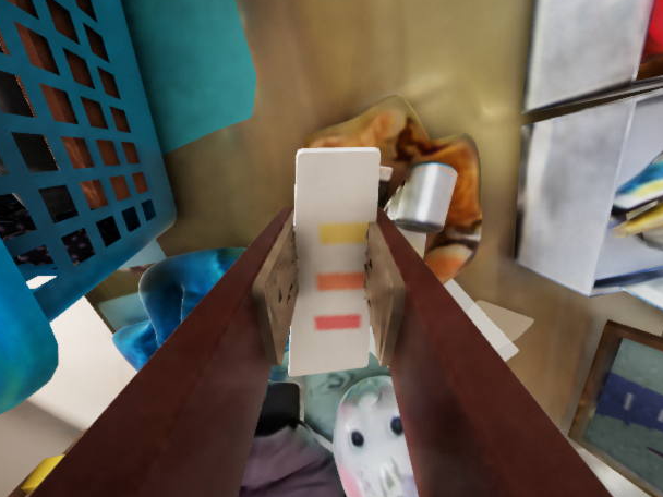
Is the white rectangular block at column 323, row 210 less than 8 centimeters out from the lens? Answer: Yep.
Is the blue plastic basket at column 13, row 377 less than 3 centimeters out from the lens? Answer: Nope.
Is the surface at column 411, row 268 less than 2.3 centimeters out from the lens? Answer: Nope.
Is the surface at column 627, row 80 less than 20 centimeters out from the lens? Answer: Yep.
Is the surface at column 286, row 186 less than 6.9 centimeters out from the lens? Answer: Nope.
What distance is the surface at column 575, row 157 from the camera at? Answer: Approximately 13.1 centimeters.
